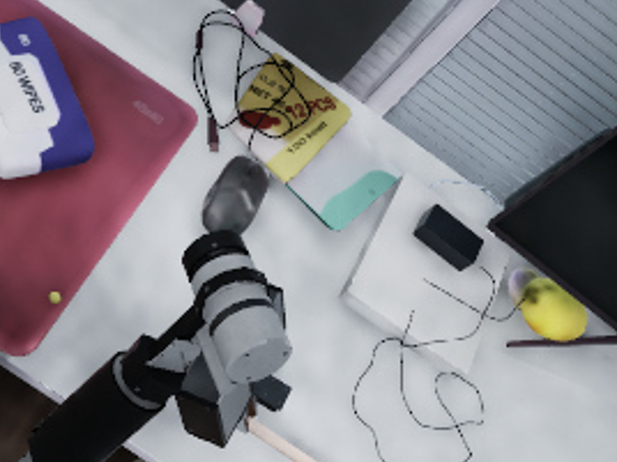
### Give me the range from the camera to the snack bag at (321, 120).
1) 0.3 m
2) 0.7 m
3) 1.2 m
3

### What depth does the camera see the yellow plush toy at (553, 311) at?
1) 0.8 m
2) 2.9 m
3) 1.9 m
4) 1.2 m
4

